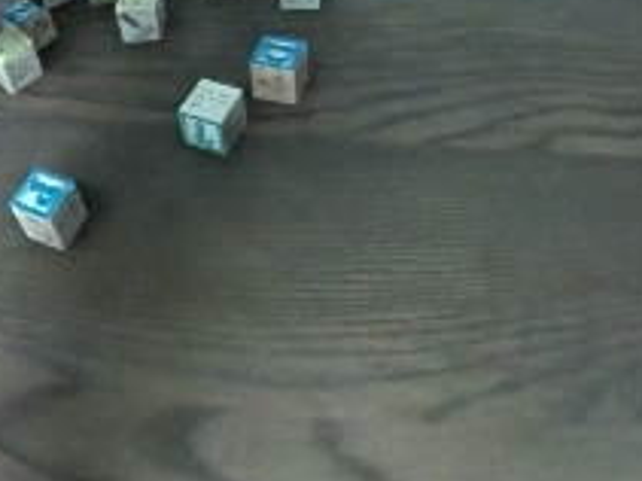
**Kindly provide the distance between the letter block near x=284, y=80 and the spot at x=591, y=363.
[1] 436 mm
[2] 252 mm**
[2] 252 mm

**Please tell me whether the spot at x=591, y=363 or the spot at x=427, y=86 is farther from the camera.
[1] the spot at x=427, y=86
[2] the spot at x=591, y=363**
[1] the spot at x=427, y=86

**Let me know the depth of the letter block near x=284, y=80.
[1] 446 mm
[2] 915 mm**
[1] 446 mm

**The spot at x=77, y=290 is how far from the spot at x=427, y=86?
[1] 130 mm
[2] 260 mm**
[2] 260 mm

**The spot at x=156, y=147 closer than 190 mm to the lens?
[1] No
[2] Yes**
[1] No

**Where along the depth axis is the spot at x=126, y=305, counting from the camera?
[1] 694 mm
[2] 382 mm**
[2] 382 mm

**So how far away from us is the spot at x=415, y=175 in this picture?
[1] 428 mm
[2] 784 mm**
[1] 428 mm

